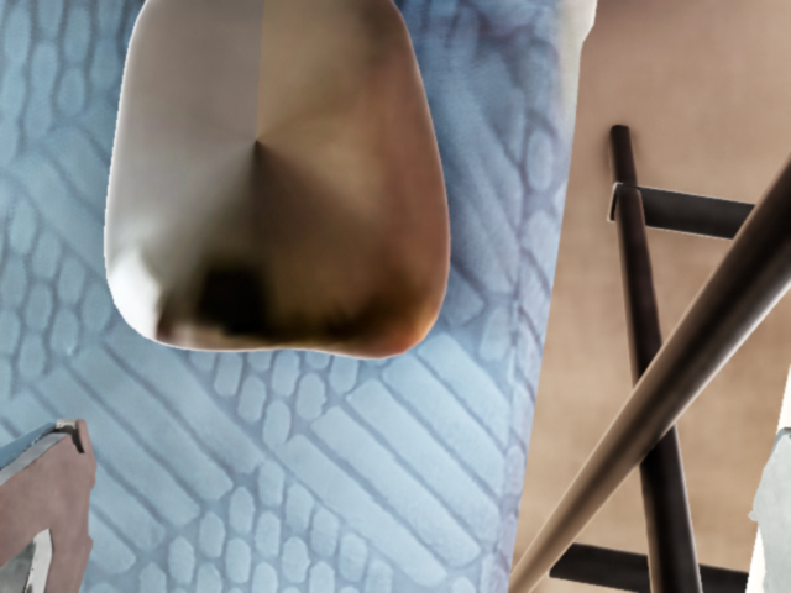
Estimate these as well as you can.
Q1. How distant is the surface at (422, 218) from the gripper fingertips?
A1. 8.7 cm

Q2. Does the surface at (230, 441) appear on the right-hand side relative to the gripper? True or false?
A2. false

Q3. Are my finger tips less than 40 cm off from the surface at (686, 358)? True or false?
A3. true

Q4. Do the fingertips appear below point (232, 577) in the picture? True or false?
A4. false

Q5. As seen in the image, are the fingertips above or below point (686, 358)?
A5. below

